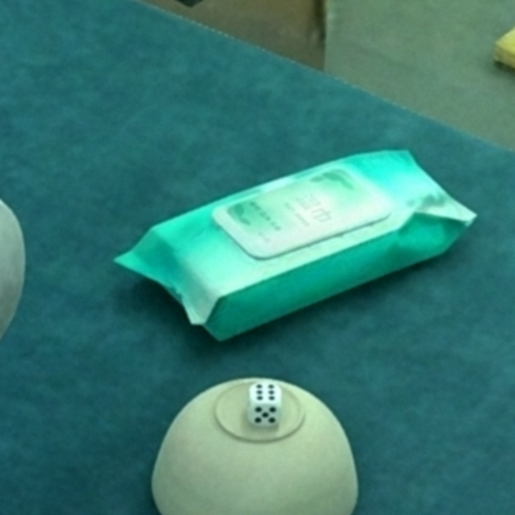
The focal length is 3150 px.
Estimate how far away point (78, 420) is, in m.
1.814
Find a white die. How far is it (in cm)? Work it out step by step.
Location: (259, 407)
Edges: (264, 382), (264, 426)
Size in the image = 426 − 382 = 44 px
True size ≈ 2.4 cm
Distance = focal length × true size / size in the image = 3150 × 2.4 / 44 = 171.8 cm
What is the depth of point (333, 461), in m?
1.743
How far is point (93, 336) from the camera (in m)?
1.875
